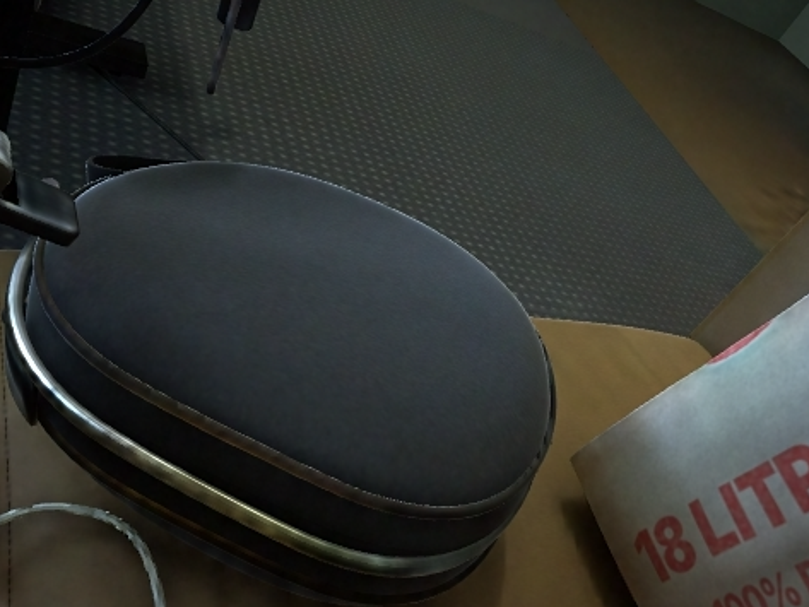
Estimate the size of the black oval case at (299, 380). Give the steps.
Actual span ≈ 22.0 cm
Edges: (25, 244), (526, 494)
Span in pixels = √((526 − 25)² + (494 − 244)²) = 560 px
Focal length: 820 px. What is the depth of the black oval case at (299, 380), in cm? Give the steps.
Depth = focal length × actual span / span in pixels = 820 × 22.0 / 560 = 32.2 cm
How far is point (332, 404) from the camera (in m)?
0.29
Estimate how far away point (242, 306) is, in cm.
30.8
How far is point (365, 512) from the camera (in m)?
0.28
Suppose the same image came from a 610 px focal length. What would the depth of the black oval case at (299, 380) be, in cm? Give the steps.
Depth = focal length × actual span / span in pixels = 610 × 22.0 / 560 = 24.0 cm
